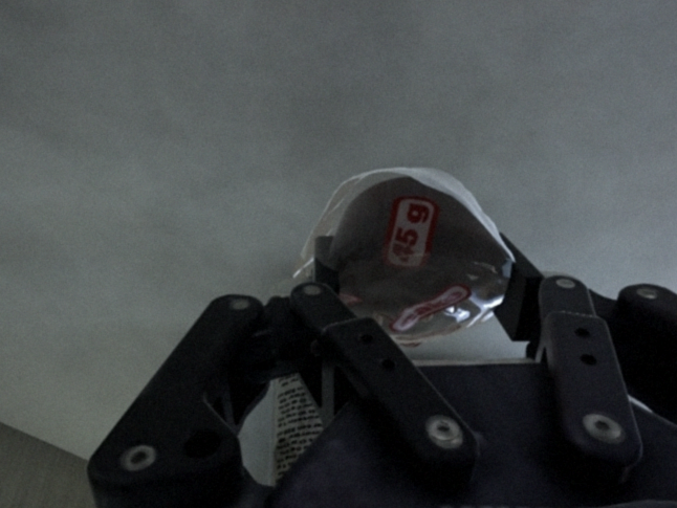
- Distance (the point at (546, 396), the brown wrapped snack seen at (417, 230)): 2.1 in
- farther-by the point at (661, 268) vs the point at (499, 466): 7.9 in
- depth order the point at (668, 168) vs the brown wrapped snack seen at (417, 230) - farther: the point at (668, 168)
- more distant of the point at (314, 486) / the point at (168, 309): the point at (168, 309)
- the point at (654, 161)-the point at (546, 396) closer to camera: the point at (546, 396)
